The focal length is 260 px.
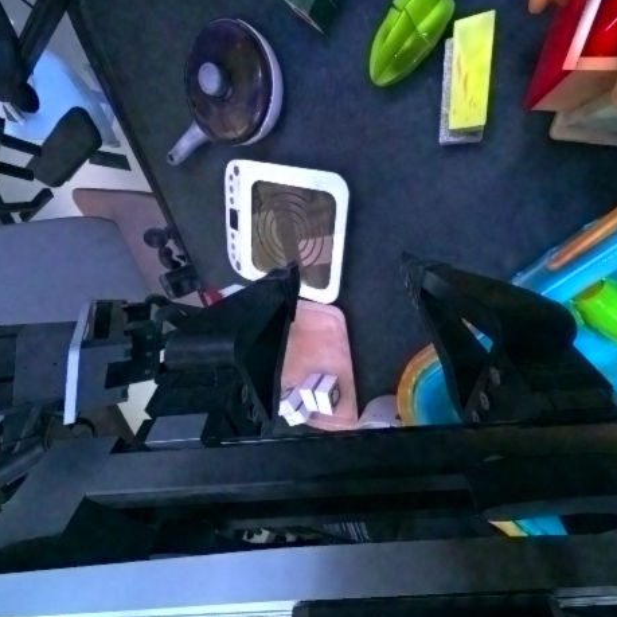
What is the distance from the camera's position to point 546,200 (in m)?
0.19

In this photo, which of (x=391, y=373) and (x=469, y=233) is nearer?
(x=469, y=233)

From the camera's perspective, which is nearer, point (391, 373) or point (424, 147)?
point (424, 147)

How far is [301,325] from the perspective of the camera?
40.3 centimetres

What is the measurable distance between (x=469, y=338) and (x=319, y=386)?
0.31 meters

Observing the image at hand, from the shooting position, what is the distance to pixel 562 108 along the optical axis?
5.80 inches

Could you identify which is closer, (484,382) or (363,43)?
(484,382)

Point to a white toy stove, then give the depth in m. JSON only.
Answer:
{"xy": [289, 225], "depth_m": 0.298}

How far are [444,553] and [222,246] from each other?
430 mm

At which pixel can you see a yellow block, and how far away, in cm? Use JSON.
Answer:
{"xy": [465, 94], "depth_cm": 16.4}

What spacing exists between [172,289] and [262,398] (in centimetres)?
39.3

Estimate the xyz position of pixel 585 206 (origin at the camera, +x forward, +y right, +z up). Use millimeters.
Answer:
(182, 238, 89)

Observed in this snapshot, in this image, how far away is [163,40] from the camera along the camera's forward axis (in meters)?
0.31

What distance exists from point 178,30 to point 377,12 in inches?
10.20

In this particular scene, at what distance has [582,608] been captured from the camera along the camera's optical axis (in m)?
0.38

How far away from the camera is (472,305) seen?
7.6 centimetres

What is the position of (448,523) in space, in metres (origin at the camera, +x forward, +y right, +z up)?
(0.365, 0.184, -0.260)

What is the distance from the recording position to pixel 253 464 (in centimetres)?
6.3

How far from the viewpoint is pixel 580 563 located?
31mm
